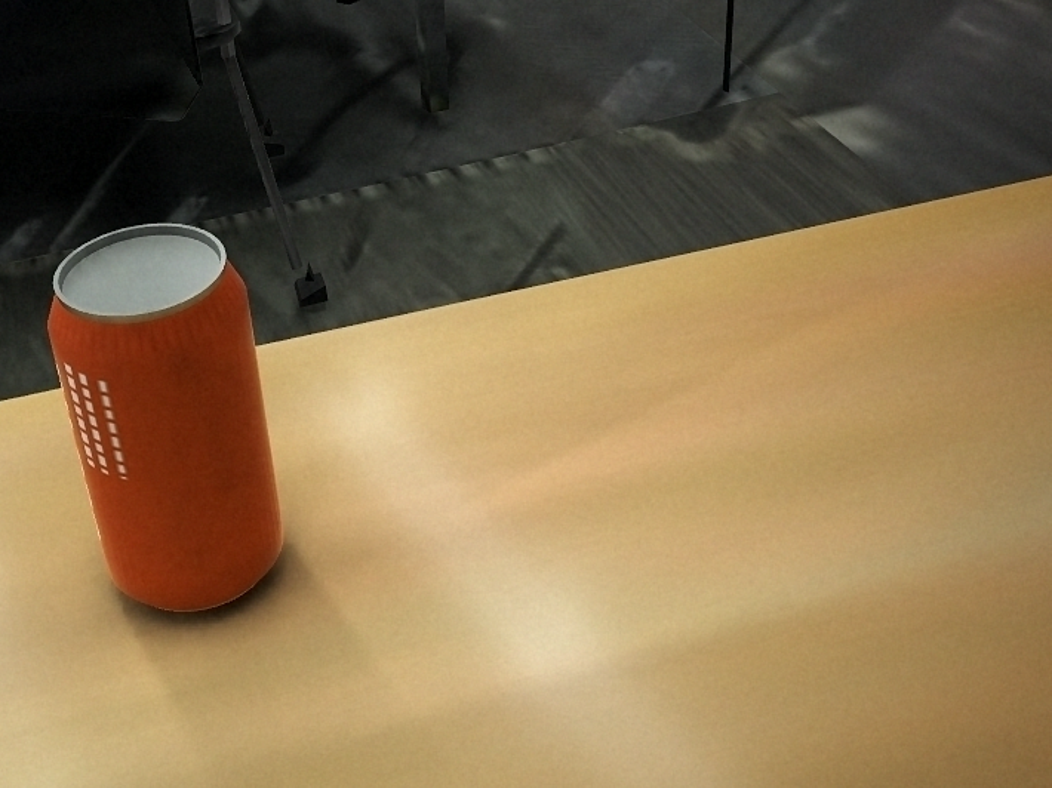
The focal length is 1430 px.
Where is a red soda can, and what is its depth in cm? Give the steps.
Pixel: (208, 501)
Endpoints: (134, 226), (193, 611)
Span in pixels = sqrt((193 - 134)^2 + (611 - 226)^2) = 389 px
Physical span: about 13.3 cm
Distance from the camera = focal length * physical span / span in pixels = 1430 * 13.3 / 389 = 48.9 cm
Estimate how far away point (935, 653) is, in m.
0.455
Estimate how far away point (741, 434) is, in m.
0.553
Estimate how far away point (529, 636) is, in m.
0.478
